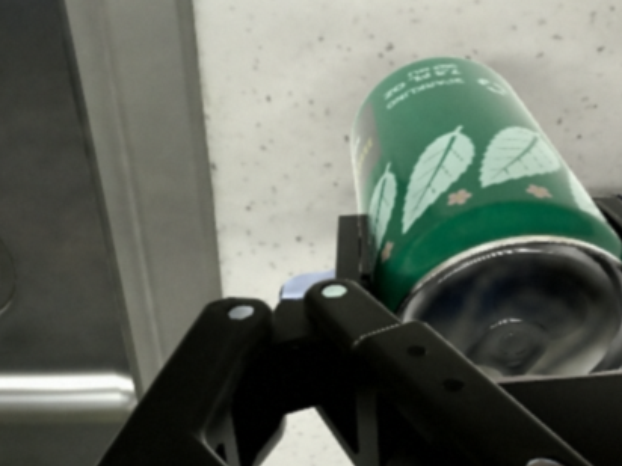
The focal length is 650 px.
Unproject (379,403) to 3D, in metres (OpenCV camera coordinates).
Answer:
(0.011, 0.026, 0.100)

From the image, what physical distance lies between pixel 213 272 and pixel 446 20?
5.96 inches

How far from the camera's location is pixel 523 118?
0.546 ft

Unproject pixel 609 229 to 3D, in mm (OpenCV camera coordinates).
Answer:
(60, -1, 129)

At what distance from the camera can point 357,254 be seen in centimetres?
14.2

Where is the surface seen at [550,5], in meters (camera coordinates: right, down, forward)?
(0.089, -0.085, 0.237)

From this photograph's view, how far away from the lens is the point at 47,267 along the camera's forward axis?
0.47 meters

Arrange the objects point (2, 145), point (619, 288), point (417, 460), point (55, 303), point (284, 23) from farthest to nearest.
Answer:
point (55, 303), point (2, 145), point (284, 23), point (619, 288), point (417, 460)

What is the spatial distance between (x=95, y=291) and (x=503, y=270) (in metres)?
0.40

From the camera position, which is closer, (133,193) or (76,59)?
(76,59)

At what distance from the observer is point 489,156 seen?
14.2 cm

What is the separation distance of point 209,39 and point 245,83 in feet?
0.07

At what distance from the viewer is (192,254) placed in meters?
0.30

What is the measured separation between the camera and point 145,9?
0.770ft

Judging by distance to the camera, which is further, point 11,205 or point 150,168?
point 11,205

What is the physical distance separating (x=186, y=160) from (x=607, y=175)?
0.592 ft

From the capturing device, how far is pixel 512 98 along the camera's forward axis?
0.589ft

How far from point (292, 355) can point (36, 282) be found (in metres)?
0.41

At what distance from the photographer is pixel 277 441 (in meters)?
0.12

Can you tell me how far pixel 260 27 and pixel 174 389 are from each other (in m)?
0.18

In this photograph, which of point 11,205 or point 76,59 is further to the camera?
point 11,205

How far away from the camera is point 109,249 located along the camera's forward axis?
30.5 cm

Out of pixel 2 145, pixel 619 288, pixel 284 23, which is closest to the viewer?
pixel 619 288
